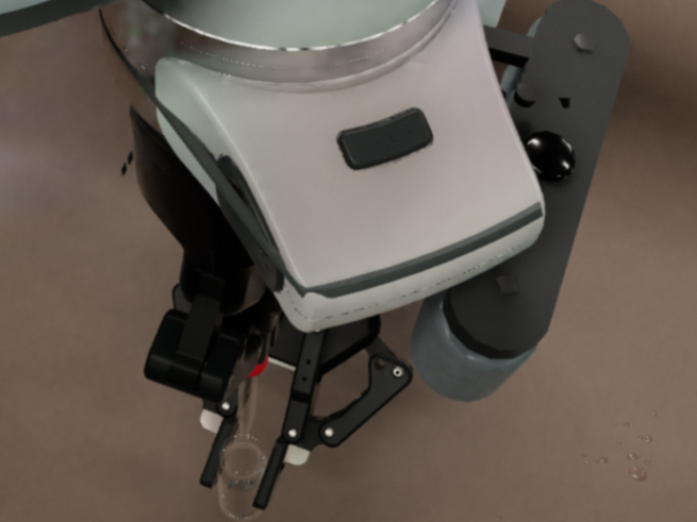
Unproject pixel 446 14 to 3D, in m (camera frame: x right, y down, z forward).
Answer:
(0.023, -0.057, 0.261)

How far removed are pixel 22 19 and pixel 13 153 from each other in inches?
23.98

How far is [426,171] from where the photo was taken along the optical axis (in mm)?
250

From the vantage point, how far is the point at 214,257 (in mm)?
331

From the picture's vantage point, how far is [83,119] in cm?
79.6

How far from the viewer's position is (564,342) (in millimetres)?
745

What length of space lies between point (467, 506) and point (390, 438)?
6.3 cm

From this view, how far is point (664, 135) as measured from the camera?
2.763 ft

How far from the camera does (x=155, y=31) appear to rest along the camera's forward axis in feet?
0.80

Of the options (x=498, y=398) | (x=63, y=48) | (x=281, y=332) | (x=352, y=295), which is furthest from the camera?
(x=63, y=48)

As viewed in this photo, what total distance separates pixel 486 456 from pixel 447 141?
47.3cm

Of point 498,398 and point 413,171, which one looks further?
point 498,398

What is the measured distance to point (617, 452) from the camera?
2.325 ft

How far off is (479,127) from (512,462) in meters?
0.47

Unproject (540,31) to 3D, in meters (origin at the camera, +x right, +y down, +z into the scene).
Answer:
(0.054, -0.065, 0.318)

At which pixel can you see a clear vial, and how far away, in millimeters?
(250, 467), 623 millimeters

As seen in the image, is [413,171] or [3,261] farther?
[3,261]

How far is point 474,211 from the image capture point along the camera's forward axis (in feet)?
0.82
